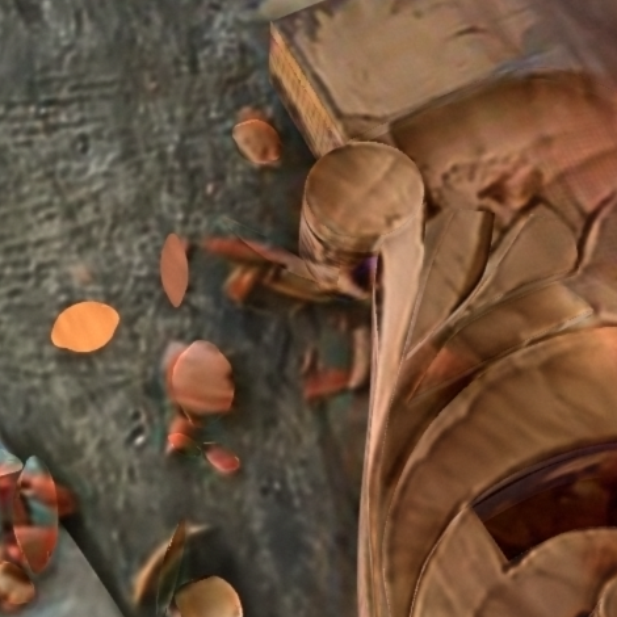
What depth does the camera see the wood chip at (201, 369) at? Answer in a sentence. Relative to the camera, the wood chip at (201, 369) sits at a depth of 58 cm.
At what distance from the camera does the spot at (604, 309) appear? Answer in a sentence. The picture puts the spot at (604, 309) at a depth of 57 cm.
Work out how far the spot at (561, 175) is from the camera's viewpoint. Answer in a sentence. Relative to the camera, the spot at (561, 175) sits at a depth of 59 cm.
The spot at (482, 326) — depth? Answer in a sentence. The spot at (482, 326) has a depth from the camera of 55 cm.
